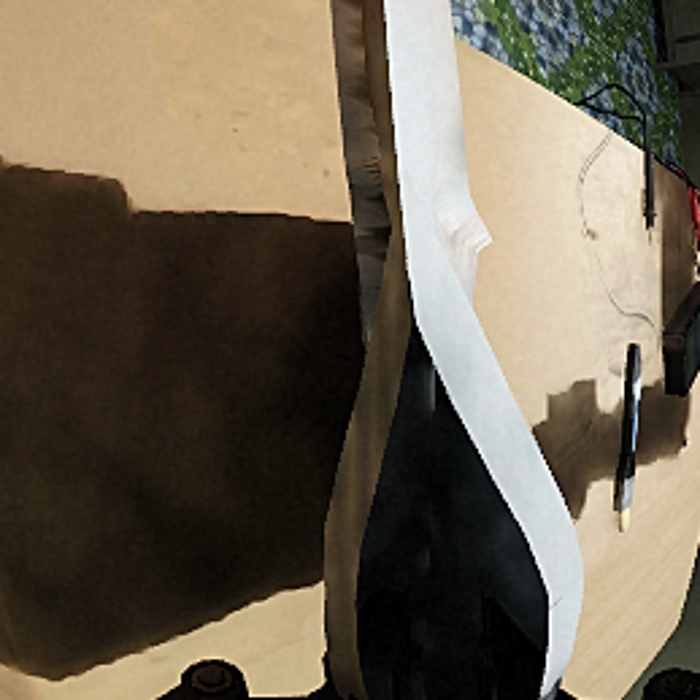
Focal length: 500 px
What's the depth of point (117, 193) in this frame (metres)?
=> 0.134 m
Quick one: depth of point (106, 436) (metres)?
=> 0.143 m
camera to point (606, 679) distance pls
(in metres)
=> 0.441 m
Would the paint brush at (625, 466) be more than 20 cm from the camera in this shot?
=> Yes
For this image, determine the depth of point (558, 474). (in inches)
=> 11.6 in
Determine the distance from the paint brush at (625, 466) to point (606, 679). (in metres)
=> 0.320 m
